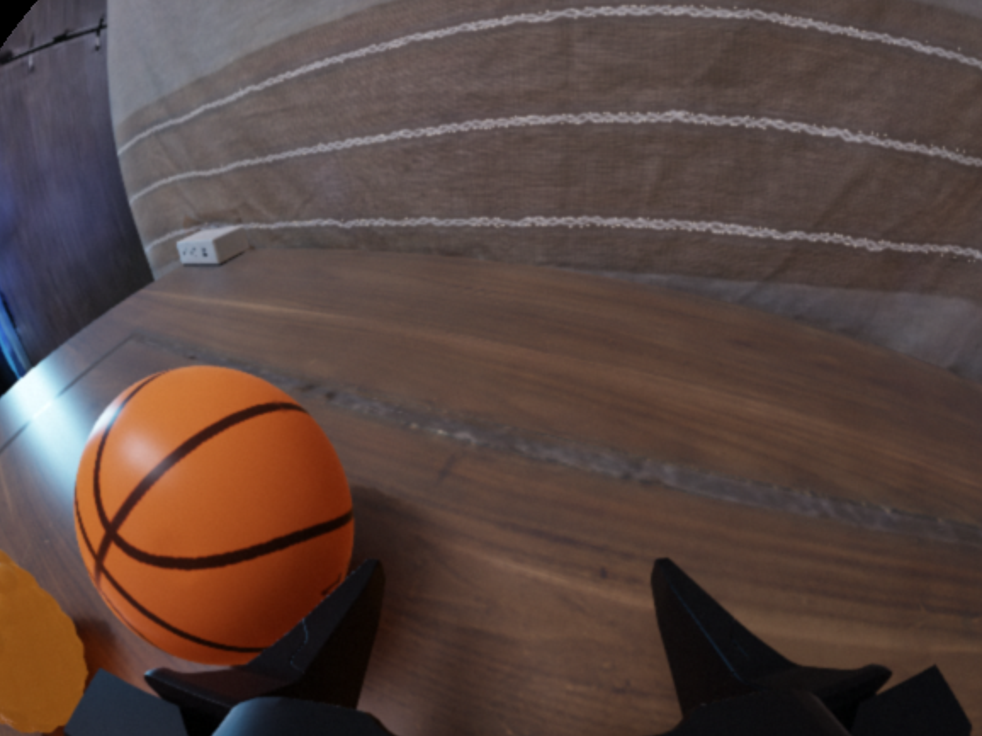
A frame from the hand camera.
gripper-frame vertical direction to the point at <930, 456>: Down.
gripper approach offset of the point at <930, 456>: 9.5 cm.
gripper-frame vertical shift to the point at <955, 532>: 4.8 cm down.
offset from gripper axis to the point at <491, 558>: 1.2 cm left / 4.4 cm down.
